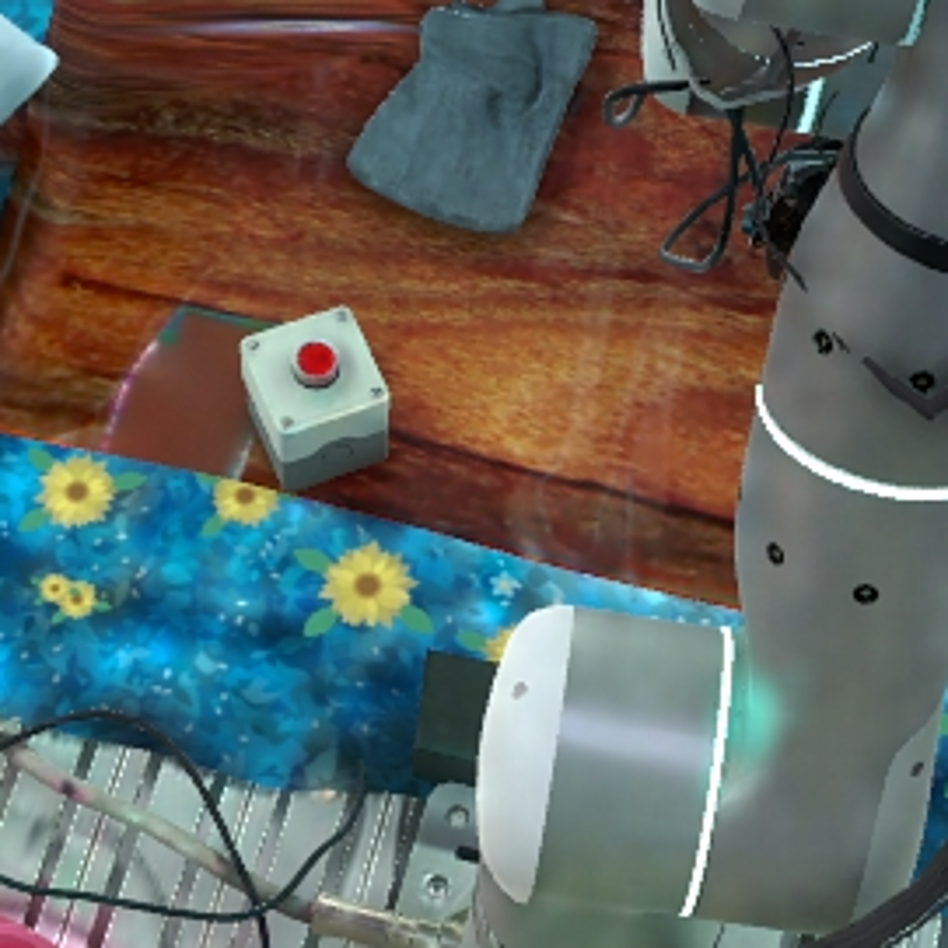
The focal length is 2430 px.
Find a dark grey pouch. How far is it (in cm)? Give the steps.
Location: (508, 82)
Endpoints: (402, 77), (555, 137)
Size in pixels = sqrt((555 - 402)^2 + (137 - 77)^2) = 164 px
True size ≈ 11.2 cm
Distance = focal length * true size / size in pixels = 2430 * 11.2 / 164 = 166.0 cm
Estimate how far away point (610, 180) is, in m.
1.65
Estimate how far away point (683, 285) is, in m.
1.62
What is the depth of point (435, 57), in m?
1.66
